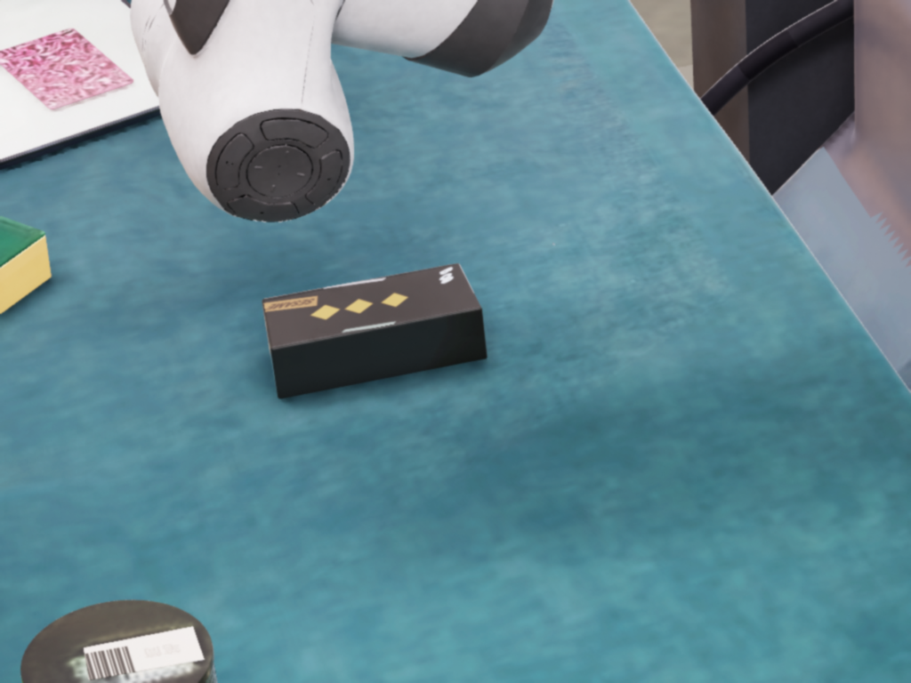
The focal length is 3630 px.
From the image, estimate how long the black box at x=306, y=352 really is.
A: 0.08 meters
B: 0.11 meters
B: 0.11 meters
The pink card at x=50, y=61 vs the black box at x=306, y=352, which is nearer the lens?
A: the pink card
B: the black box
B: the black box
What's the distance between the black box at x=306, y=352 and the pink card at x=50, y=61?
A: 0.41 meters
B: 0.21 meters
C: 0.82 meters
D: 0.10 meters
A: 0.41 meters
